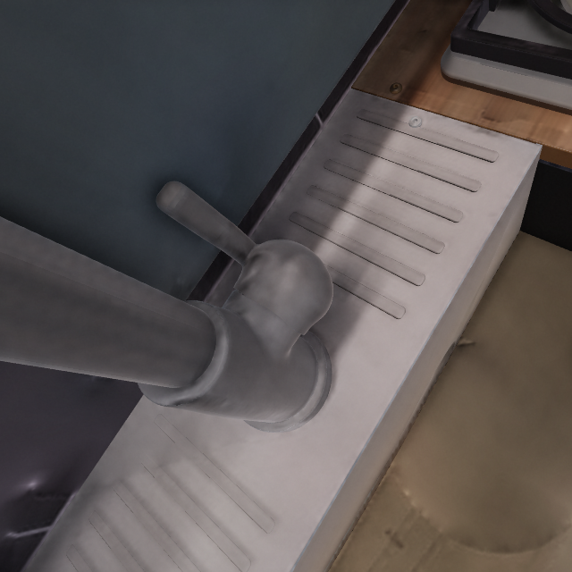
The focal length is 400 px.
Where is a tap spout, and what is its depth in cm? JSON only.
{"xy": [35, 310], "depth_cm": 7.3}
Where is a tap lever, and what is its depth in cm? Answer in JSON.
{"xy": [287, 264], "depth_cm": 14.3}
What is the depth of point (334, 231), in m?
0.211
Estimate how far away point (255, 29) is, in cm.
12.0
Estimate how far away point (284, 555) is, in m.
0.168
